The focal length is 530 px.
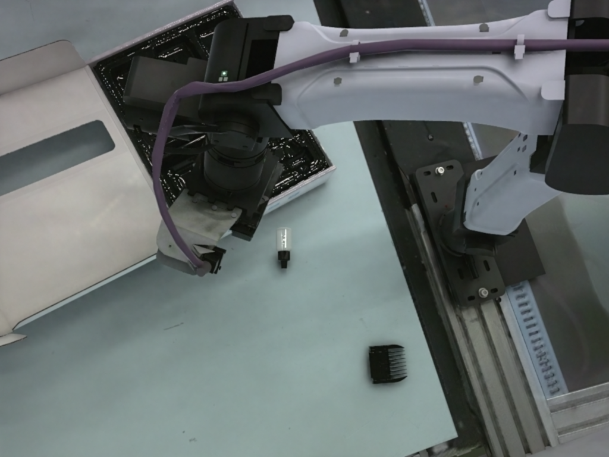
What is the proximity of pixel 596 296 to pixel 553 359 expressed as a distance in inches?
4.63

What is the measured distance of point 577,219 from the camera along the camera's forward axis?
30.89 inches

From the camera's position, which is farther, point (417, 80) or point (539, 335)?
point (539, 335)

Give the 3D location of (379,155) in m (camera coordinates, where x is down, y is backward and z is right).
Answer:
(-0.107, -0.781, 0.111)

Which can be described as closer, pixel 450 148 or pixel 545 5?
pixel 450 148

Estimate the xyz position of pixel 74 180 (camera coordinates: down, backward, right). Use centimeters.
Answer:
(-5.6, -62.4, -27.1)

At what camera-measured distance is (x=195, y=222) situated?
1.593 ft

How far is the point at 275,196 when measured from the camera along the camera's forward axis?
2.217ft

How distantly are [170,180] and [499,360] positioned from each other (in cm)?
50.5

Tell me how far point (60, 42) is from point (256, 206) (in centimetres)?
31.8

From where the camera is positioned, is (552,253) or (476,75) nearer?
(476,75)

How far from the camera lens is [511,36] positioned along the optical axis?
0.310 m

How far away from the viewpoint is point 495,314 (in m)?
0.738

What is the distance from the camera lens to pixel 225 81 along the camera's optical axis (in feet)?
1.196

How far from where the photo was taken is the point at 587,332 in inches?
29.58

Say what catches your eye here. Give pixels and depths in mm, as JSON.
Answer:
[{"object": "small oil bottle", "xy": [286, 235], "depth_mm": 701}, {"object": "black guide comb", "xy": [380, 370], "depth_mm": 691}]

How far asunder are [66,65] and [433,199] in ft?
1.653

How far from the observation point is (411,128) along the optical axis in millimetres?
774
